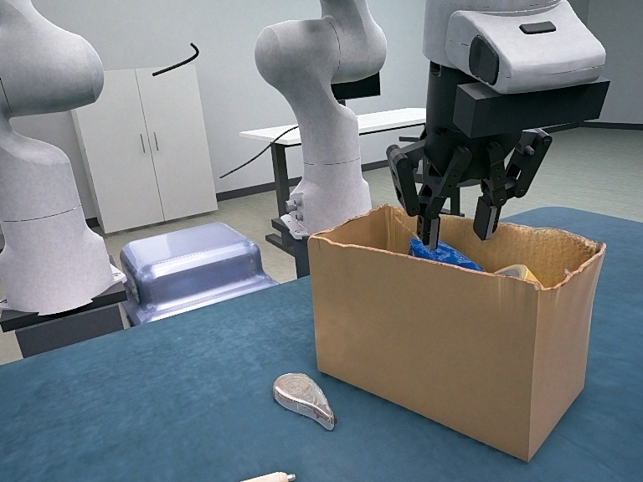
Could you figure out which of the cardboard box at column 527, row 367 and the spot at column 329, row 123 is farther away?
The spot at column 329, row 123 is further.

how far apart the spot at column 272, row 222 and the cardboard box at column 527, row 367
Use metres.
About 0.769m, straight-line.

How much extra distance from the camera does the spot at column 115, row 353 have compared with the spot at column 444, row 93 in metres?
It's 0.264m farther away.

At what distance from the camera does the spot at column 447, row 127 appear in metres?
The depth is 0.367m.

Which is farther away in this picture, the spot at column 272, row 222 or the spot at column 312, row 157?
The spot at column 272, row 222 is more distant.

